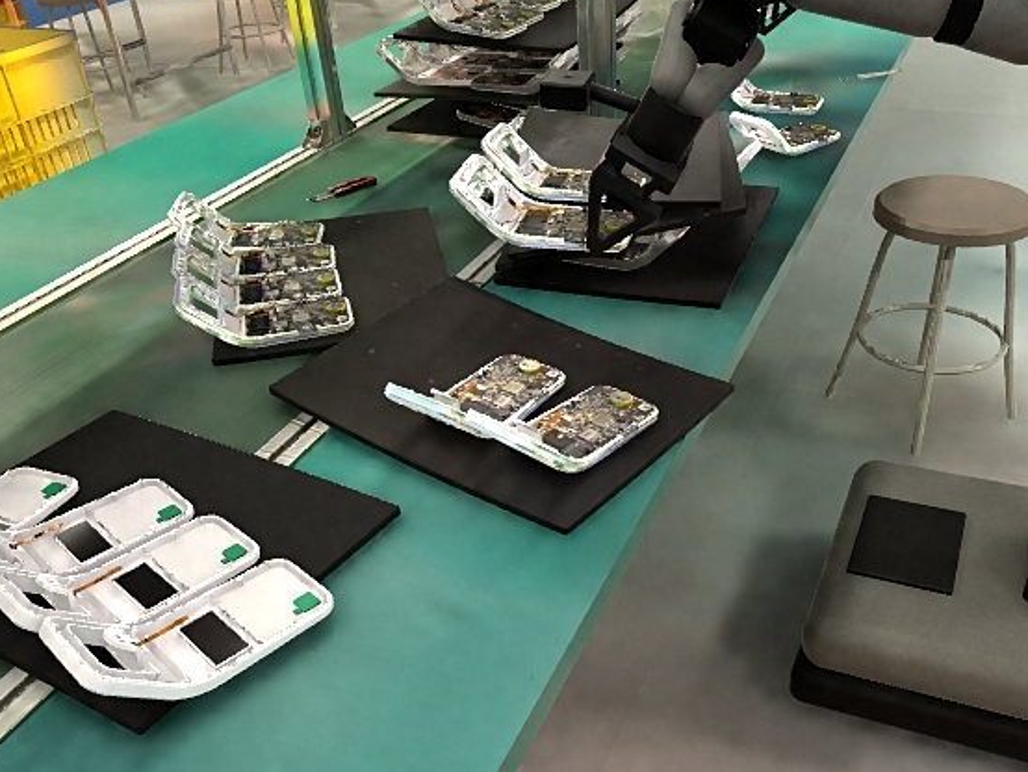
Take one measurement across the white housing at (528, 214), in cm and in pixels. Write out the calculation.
True size ≈ 13.6 cm
Edge pixels: (451, 178), (586, 242)
Apparent size = √((586 − 451)² + (242 − 178)²) = 149 px
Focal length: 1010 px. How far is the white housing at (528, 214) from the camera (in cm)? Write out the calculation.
Distance from the camera = focal length × true size / apparent size = 1010 × 13.6 / 149 = 92.2 cm
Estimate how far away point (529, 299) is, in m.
1.095
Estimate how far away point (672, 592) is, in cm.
176.7
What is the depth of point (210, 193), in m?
1.418
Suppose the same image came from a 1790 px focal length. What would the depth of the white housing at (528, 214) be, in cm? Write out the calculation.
Distance from the camera = focal length × true size / apparent size = 1790 × 13.6 / 149 = 163.4 cm
